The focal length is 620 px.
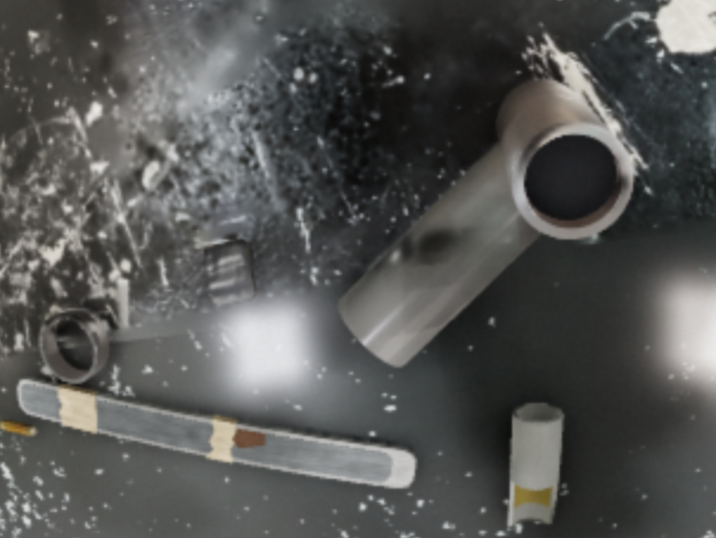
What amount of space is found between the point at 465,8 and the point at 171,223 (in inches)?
5.86

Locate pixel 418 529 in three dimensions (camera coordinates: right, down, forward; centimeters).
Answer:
(2.7, 12.1, 27.2)

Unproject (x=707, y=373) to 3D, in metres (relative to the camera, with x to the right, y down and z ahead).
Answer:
(0.153, 0.045, 0.242)

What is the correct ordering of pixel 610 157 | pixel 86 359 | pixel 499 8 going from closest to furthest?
1. pixel 610 157
2. pixel 499 8
3. pixel 86 359

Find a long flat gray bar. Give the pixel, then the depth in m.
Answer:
(93, 415), 0.275 m

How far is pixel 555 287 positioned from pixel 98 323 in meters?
0.201

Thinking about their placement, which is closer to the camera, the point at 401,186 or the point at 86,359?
the point at 401,186

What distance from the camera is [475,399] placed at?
0.842 ft

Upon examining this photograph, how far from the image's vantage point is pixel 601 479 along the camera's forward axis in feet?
0.843

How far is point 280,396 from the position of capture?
267 millimetres

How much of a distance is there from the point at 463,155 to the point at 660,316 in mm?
107

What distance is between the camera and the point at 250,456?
0.882 ft

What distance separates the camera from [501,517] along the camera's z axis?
266 millimetres

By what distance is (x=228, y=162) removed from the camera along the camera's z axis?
0.250 m

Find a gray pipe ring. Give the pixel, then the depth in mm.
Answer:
[55,368], 268 mm

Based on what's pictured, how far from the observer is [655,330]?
24.1cm

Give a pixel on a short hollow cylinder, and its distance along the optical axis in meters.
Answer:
(527, 444), 0.236 meters

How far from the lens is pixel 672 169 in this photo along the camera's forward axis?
22.8cm

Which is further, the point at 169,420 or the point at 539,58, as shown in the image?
the point at 169,420

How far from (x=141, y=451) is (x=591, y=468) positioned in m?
0.212
